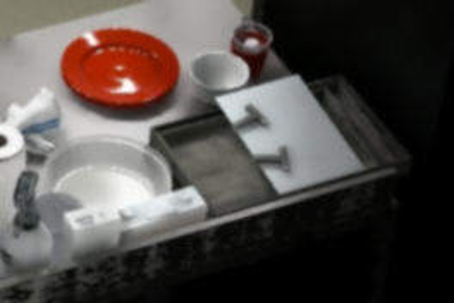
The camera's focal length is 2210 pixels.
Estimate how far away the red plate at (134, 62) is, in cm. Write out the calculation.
Physical size ≈ 25.9 cm
Opposite edges: (61, 66), (180, 66)
Size in the image = 180 - 61 = 119 px
Depth = focal length * physical size / size in the image = 2210 * 25.9 / 119 = 481.0 cm
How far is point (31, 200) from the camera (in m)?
4.194
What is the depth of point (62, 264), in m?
4.267
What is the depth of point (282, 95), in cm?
467.2
